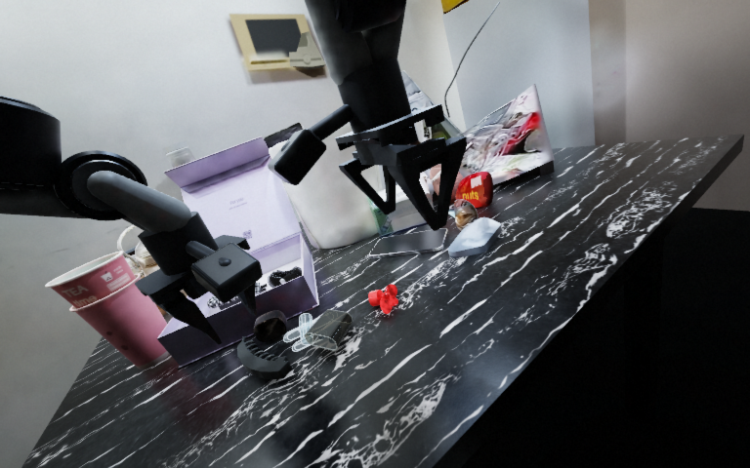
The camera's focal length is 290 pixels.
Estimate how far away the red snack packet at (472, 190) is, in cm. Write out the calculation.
Physical size ≈ 7.6 cm
Endpoints: (457, 190), (493, 190)
Size in the image = 493 − 457 = 36 px
Distance from the camera = focal length × physical size / size in the image = 290 × 7.6 / 36 = 61.2 cm
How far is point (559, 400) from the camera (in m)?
0.914
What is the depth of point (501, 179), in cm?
64.4
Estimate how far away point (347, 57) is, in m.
0.223
